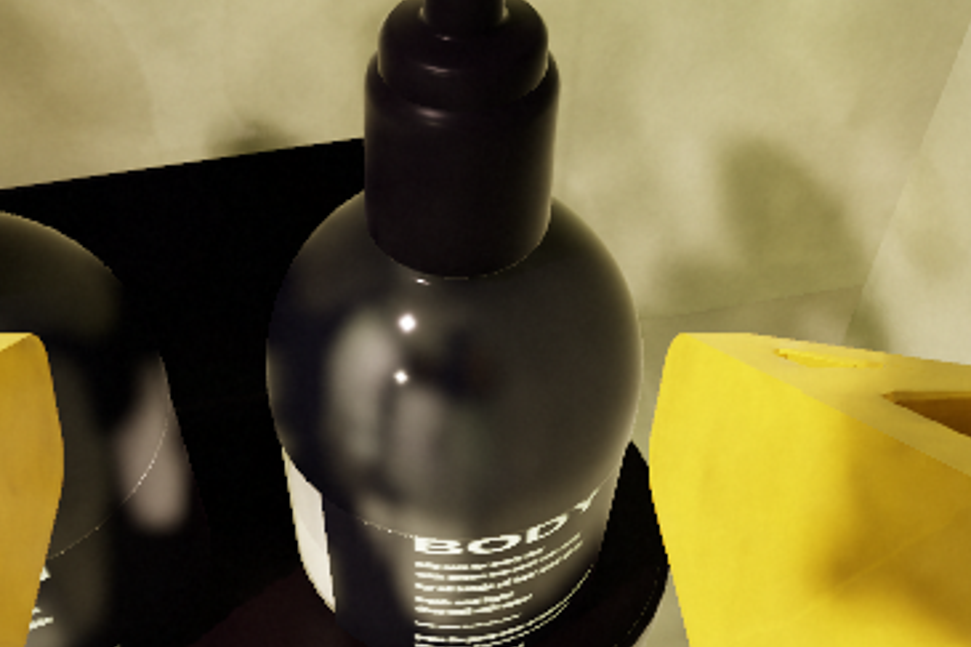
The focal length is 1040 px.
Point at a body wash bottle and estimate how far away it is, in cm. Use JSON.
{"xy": [437, 515], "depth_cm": 16.8}
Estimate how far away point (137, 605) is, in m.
0.199
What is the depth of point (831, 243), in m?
0.266
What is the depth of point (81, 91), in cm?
20.2
